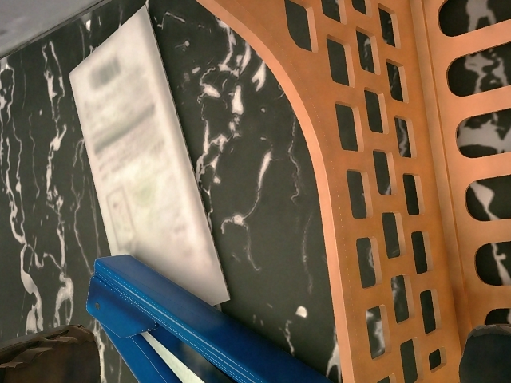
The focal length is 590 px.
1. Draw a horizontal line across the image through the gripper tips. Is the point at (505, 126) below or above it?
above
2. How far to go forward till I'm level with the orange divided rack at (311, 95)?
0.089 m
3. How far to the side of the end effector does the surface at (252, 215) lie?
left: 0.005 m
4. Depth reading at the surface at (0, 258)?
0.447 m
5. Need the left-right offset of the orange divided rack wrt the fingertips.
right: 0.012 m
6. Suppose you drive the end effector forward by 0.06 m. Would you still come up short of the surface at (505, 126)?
yes
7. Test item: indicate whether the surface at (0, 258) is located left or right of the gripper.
left
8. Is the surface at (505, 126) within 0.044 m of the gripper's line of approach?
no
